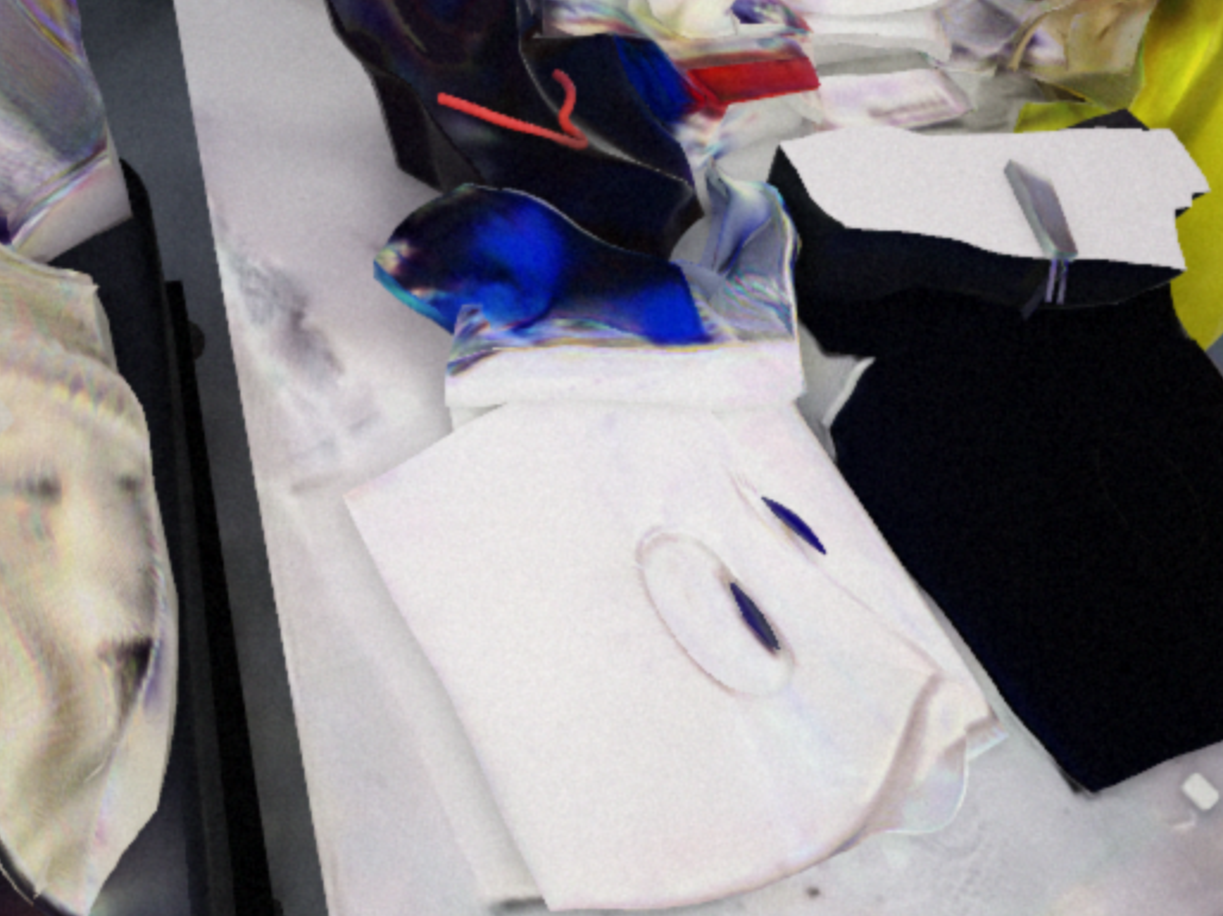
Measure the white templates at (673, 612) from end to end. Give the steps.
Physical size ≈ 55.0 cm
Edges: (567, 400), (802, 870)
Apparent size = √((802 - 567)² + (870 - 400)²) = 525 px
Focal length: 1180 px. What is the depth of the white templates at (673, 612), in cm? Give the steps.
Depth = focal length × physical size / apparent size = 1180 × 55.0 / 525 = 123.6 cm
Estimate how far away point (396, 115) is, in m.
1.404
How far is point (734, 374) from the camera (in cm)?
132.4
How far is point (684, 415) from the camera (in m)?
1.340
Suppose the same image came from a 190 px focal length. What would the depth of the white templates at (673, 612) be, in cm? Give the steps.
Depth = focal length × physical size / apparent size = 190 × 55.0 / 525 = 19.9 cm
